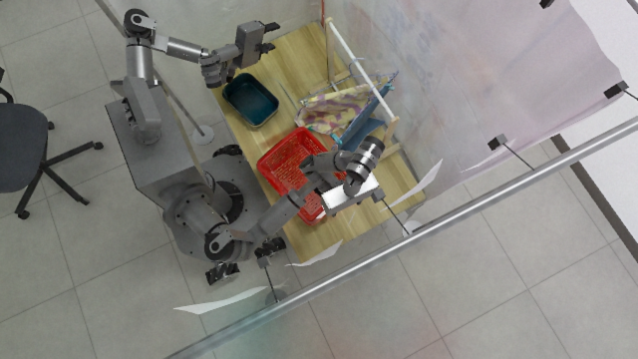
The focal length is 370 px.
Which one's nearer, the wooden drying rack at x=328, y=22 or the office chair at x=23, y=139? When the wooden drying rack at x=328, y=22 and the office chair at x=23, y=139 are compared by distance to the camera, the closer is the wooden drying rack.
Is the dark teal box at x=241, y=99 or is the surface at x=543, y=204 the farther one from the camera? Between the dark teal box at x=241, y=99 and the surface at x=543, y=204, the object deeper in the scene is the surface at x=543, y=204.
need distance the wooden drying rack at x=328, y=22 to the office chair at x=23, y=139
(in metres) A string stretched from the wooden drying rack at x=328, y=22 to the office chair at x=23, y=139 would measure 1.72 m.
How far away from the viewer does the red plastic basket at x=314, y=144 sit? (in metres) The camera is separated from the red plastic basket at x=314, y=144 by 1.54 m.
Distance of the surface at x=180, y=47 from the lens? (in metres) The picture puts the surface at x=180, y=47 at a depth of 1.31 m.
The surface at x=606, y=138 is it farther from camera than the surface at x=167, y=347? Nope.
